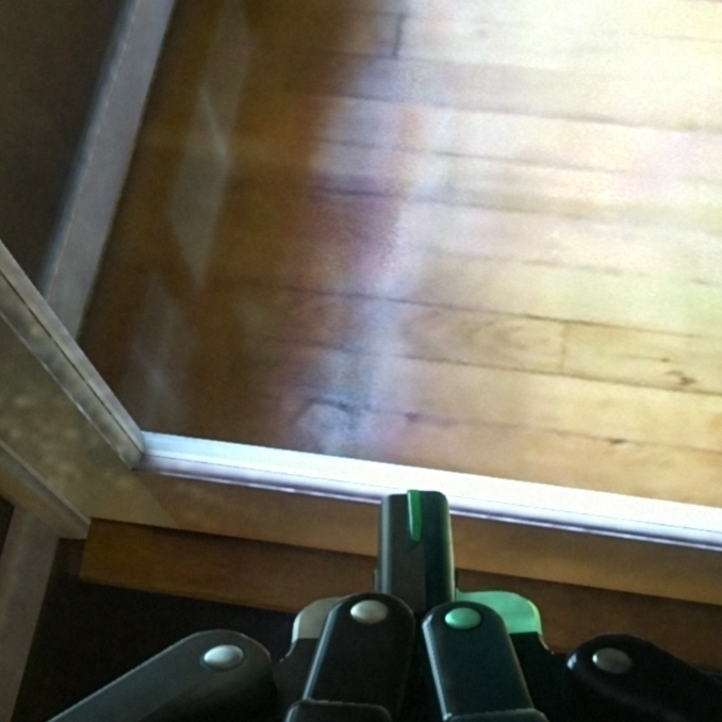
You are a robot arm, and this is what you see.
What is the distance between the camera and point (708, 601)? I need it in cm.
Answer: around 110.7 centimeters
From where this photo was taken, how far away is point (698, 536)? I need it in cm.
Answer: around 92.9 centimeters
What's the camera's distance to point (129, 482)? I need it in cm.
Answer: around 103.0 centimeters
